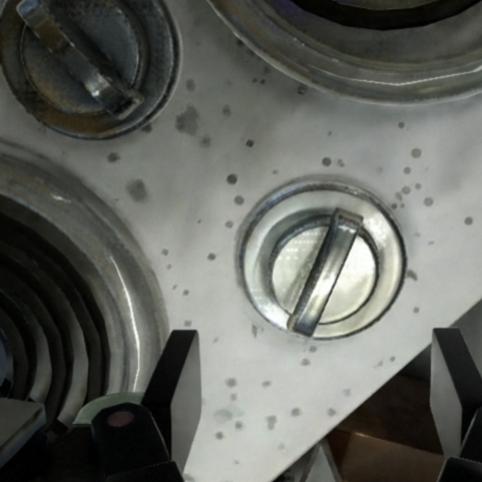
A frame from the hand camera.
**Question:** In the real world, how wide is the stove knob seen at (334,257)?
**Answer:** Approximately 3.5 cm.

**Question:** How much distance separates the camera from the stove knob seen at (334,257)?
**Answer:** Approximately 21.9 cm.

